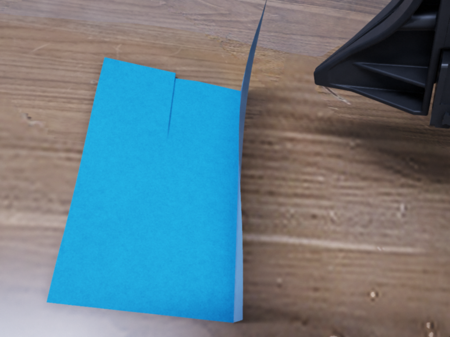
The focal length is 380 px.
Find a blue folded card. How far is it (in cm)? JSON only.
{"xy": [140, 121], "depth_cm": 34.1}
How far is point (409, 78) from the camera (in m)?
0.230
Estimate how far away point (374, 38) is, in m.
0.222
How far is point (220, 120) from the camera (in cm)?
36.0
